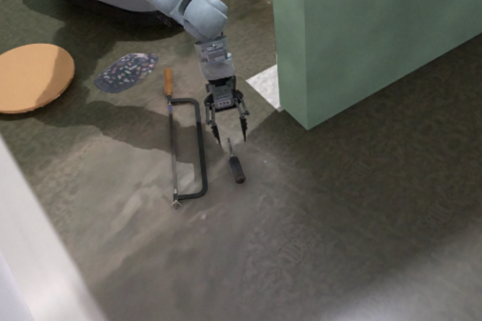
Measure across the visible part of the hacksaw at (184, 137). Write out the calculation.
Physical size ≈ 8.3 cm
Endpoints: (170, 138), (202, 136)
Size in the image = √((202 - 170)² + (138 - 136)²) = 32 px
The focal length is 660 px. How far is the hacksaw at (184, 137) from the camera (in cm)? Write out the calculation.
Depth = focal length · physical size / size in the image = 660 · 8.3 / 32 = 171.2 cm
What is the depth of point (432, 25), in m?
1.671
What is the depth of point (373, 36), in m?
1.574
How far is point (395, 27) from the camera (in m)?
1.596
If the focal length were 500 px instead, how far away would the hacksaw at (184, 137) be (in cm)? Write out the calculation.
Depth = focal length · physical size / size in the image = 500 · 8.3 / 32 = 129.7 cm
